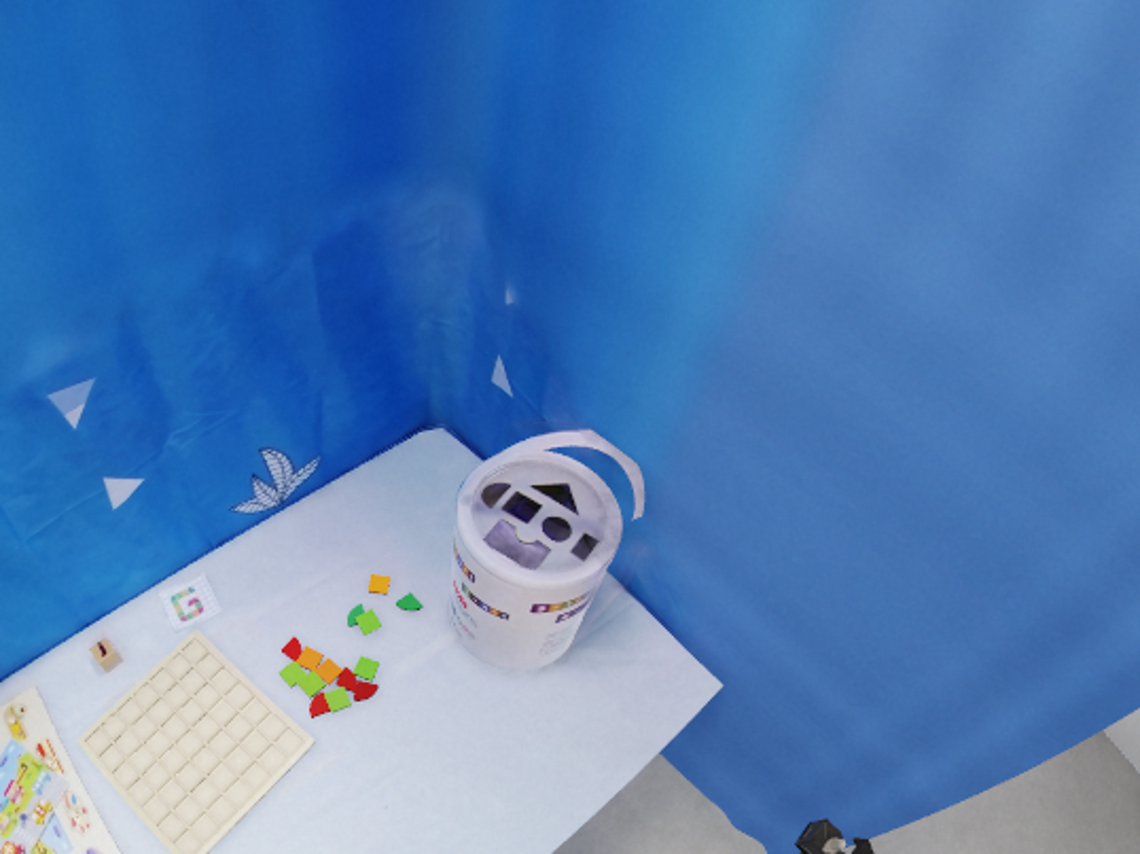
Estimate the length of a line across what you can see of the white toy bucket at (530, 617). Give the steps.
Real span ≈ 15.4 cm
Opposite edges: (451, 591), (578, 627)
Apparent span = √((578 − 451)² + (627 − 591)²) = 132 px
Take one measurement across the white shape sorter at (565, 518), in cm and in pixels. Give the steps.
Real span ≈ 17.9 cm
Opposite edges: (481, 462), (616, 552)
Apparent span = √((616 − 481)² + (552 − 462)²) = 162 px
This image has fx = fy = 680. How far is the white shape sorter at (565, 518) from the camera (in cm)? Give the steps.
Depth = focal length × real span ÷ apparent span = 680 × 17.9 ÷ 162 = 75.1 cm
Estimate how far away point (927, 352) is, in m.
0.450
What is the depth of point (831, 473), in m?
0.580
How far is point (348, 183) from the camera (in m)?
0.667
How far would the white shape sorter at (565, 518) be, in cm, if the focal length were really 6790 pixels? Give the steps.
Depth = focal length × real span ÷ apparent span = 6790 × 17.9 ÷ 162 = 750.3 cm
